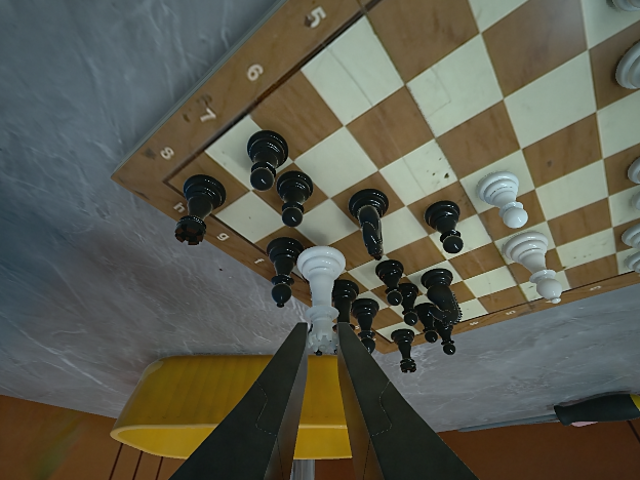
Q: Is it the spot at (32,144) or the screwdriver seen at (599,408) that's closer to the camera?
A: the spot at (32,144)
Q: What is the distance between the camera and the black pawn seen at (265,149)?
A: 0.118 meters
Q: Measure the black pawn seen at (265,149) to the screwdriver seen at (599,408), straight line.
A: 0.519 meters
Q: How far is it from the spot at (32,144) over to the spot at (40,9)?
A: 0.061 meters
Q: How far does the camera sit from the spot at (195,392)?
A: 0.278 meters
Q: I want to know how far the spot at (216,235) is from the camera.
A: 0.166 meters
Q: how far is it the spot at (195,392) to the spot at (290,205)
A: 0.230 meters
